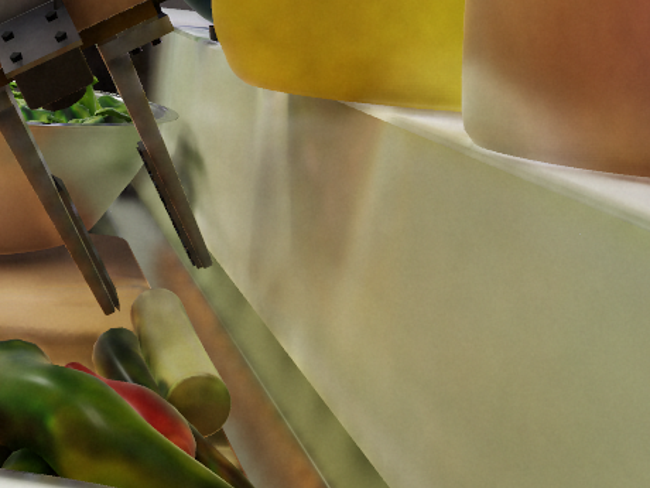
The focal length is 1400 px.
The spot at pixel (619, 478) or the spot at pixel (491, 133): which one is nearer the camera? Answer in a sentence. The spot at pixel (619, 478) is nearer the lens.
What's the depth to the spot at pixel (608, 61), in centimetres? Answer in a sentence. It's about 28.9 centimetres away.
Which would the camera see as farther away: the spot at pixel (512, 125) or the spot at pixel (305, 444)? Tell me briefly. the spot at pixel (305, 444)
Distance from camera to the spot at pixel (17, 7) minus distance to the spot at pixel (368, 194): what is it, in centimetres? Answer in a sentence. It's 8.2 centimetres farther away.
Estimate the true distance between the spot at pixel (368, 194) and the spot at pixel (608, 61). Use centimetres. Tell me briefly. Looks like 11.8 centimetres.
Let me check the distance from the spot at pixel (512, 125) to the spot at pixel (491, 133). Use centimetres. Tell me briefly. Approximately 0.8 centimetres.
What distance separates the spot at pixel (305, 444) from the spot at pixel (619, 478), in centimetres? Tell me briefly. 15.7 centimetres
